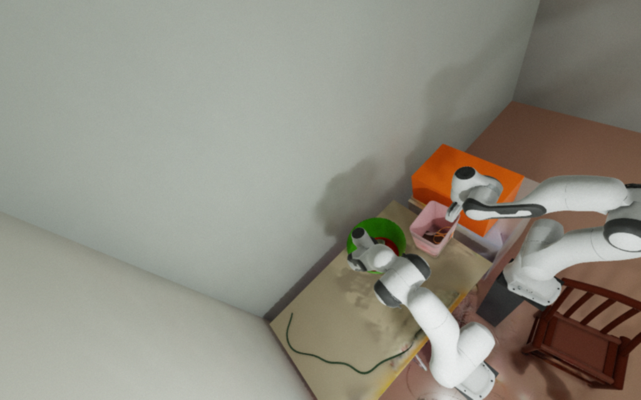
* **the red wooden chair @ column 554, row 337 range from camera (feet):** 5.1
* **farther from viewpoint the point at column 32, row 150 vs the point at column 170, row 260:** point at column 170, row 260
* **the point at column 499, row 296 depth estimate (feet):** 4.8
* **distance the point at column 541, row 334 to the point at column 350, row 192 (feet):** 4.6
